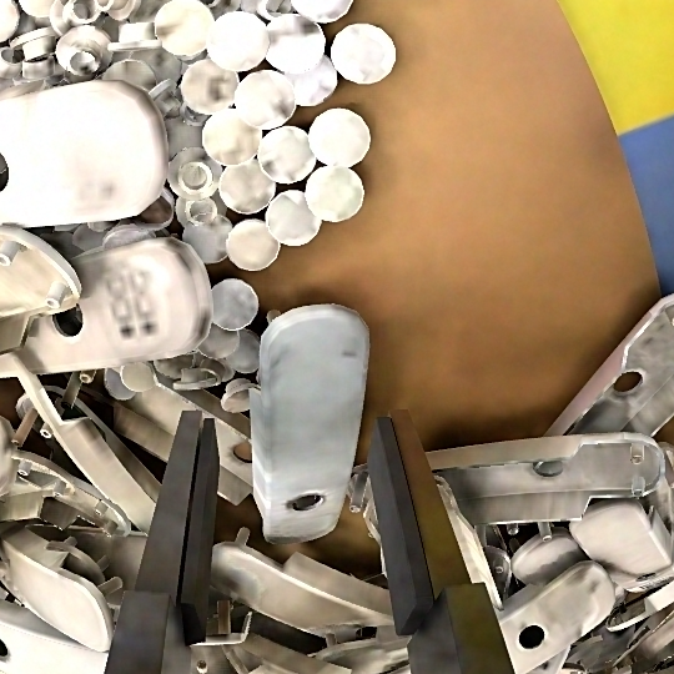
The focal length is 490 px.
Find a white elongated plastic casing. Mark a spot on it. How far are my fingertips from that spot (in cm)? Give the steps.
Where the fingertips would meet: pixel (295, 440), depth ≈ 10.3 cm
White elongated plastic casing: pixel (306, 459), depth ≈ 12.0 cm
Forward = object depth - fingertip depth = 12.0 - 10.3 = 1.7 cm
Right of the fingertips ≈ 0.4 cm
Down from the fingertips ≈ 0.8 cm
Total distance = √(forward² + right² + down²) = √(1.7² + 0.4² + 0.8²) = 1.9 cm
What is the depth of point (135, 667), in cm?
5.3
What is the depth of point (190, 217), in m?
0.097
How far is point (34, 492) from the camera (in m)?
0.143
